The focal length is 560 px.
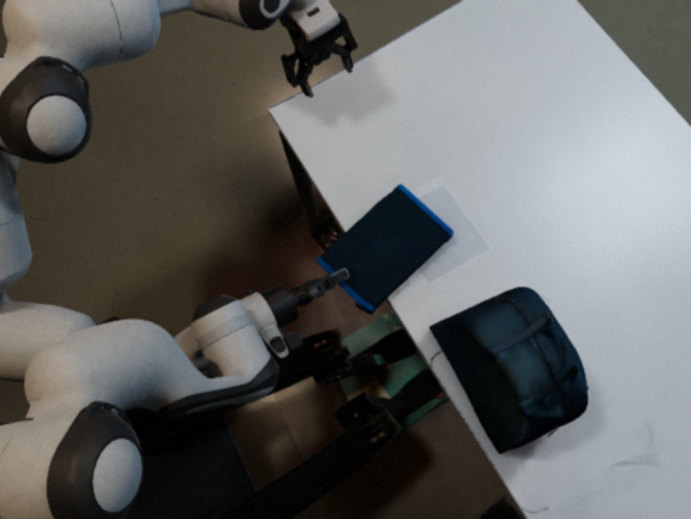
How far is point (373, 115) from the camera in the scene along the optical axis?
1289mm

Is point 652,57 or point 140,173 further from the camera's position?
point 652,57

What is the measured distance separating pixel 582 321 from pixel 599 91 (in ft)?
1.78

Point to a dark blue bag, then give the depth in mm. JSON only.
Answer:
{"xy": [533, 367], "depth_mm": 862}

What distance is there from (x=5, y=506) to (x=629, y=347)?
106.9 cm

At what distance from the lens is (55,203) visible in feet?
6.68

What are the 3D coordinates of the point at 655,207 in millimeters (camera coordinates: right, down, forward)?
(659, -111, 1216)

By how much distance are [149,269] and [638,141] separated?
1.54 m

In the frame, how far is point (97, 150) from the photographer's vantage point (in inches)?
82.71

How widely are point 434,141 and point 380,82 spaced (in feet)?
0.64

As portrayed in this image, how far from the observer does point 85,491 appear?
50.5 cm

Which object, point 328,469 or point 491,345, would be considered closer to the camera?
point 491,345

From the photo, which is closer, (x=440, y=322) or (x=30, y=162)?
(x=440, y=322)

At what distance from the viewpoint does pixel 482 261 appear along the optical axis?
1.18m

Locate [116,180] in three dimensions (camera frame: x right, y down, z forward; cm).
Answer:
(-84.9, -29.2, 206.2)

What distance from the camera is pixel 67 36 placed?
0.66 m

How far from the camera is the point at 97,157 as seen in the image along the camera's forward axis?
2092mm

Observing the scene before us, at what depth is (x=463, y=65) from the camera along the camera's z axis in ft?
4.36
